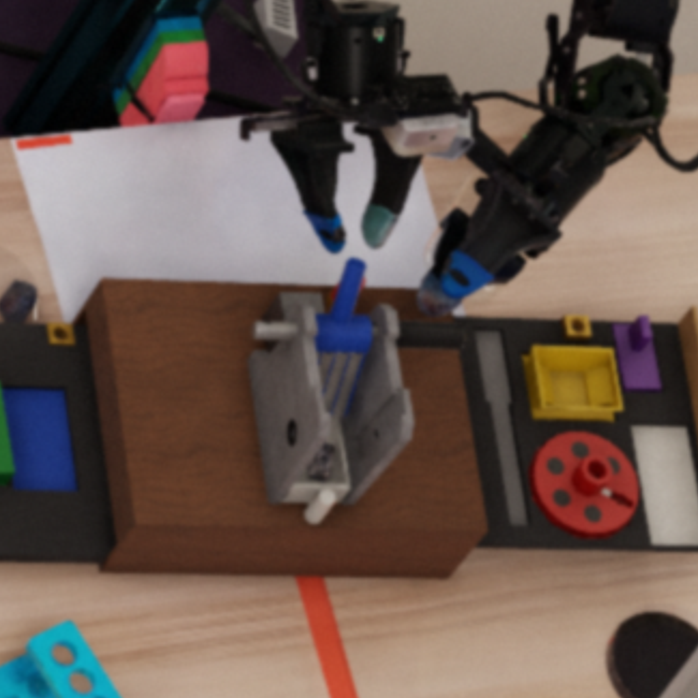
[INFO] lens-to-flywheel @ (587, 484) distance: 4.44 m
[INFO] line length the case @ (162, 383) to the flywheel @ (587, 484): 0.31 m
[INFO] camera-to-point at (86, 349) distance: 4.41 m
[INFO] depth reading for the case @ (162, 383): 4.35 m
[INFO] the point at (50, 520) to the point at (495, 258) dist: 0.34 m
